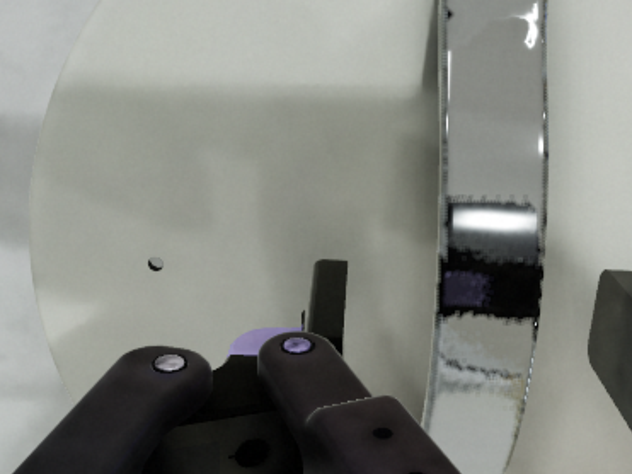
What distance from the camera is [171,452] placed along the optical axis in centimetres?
11.4

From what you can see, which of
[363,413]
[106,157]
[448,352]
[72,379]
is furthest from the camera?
[72,379]

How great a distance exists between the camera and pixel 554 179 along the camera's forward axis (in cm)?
18.2

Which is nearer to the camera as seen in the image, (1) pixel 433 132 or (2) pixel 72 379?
(1) pixel 433 132

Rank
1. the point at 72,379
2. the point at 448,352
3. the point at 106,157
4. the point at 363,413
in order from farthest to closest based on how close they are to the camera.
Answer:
the point at 72,379 > the point at 106,157 > the point at 448,352 > the point at 363,413

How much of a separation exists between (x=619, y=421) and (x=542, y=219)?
0.258 ft

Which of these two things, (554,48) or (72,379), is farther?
(72,379)

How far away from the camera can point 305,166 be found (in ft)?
0.600

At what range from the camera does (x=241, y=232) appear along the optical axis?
0.620 ft

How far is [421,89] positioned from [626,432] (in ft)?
0.351

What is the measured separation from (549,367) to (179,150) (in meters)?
0.106

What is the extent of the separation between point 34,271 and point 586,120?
13.5cm

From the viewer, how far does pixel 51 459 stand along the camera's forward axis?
9.4cm

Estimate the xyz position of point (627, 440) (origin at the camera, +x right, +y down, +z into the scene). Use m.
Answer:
(0.083, 0.054, 0.207)

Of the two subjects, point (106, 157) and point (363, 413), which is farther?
point (106, 157)

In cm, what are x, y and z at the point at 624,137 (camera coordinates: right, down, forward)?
(7.1, -2.3, 17.9)

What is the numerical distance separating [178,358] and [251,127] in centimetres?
7.8

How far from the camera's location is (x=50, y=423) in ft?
1.112

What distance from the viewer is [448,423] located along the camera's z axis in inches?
6.78

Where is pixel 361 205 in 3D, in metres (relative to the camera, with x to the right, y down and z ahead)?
(0.011, -0.007, 0.186)

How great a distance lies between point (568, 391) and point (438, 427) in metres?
0.048

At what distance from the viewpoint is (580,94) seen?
0.576 feet

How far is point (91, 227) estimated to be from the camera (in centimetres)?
19.0
